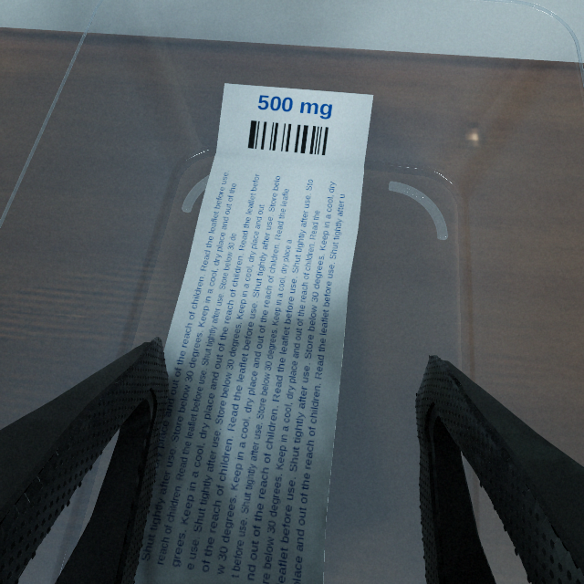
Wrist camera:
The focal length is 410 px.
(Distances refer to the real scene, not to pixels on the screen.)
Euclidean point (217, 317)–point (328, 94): 0.078 m
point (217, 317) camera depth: 0.115 m
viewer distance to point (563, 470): 0.056 m
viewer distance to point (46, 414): 0.063 m
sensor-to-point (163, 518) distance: 0.099 m
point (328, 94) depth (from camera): 0.131 m
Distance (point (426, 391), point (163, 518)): 0.069 m
